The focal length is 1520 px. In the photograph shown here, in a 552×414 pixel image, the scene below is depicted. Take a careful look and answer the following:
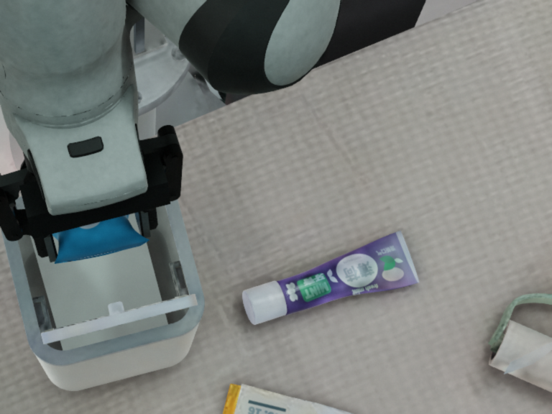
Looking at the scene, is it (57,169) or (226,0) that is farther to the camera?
(57,169)

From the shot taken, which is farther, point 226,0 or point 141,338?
point 141,338

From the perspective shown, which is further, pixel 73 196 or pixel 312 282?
pixel 312 282

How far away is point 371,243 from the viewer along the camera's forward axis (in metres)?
1.378

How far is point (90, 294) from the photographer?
1.307m

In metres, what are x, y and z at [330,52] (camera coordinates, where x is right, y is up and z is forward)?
(0.058, 0.164, 1.626)

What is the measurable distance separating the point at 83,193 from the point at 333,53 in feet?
2.440

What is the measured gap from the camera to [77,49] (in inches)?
34.69

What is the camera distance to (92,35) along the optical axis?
2.886ft

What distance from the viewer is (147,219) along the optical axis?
1.110 m

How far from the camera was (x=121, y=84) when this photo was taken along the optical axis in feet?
3.081

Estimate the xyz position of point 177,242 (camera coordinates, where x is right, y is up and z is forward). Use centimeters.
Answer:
(-7.7, -2.8, 120.3)

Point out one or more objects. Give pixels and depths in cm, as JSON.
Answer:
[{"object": "lint roller", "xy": [512, 356], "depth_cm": 132.9}, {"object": "purple toothpaste tube", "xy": [387, 256], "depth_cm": 137.4}]

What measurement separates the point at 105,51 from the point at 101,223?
0.816 ft

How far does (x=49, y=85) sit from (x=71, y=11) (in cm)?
6.7

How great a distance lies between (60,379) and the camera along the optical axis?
125.3cm

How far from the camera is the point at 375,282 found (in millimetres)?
1365

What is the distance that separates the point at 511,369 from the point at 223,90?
20.62 inches
